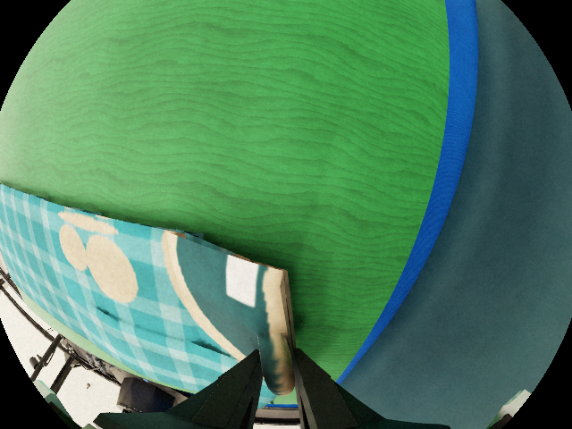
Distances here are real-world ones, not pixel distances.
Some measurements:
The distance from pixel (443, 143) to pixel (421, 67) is 13.9 centimetres.
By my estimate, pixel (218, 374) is 11.2 centimetres from the camera.
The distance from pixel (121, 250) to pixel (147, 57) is 10.2 centimetres.
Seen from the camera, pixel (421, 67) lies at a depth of 7.5 centimetres.
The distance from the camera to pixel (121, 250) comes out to 8.8 centimetres.
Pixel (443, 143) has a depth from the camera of 17.3 centimetres.
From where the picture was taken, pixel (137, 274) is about 9.3 centimetres away.
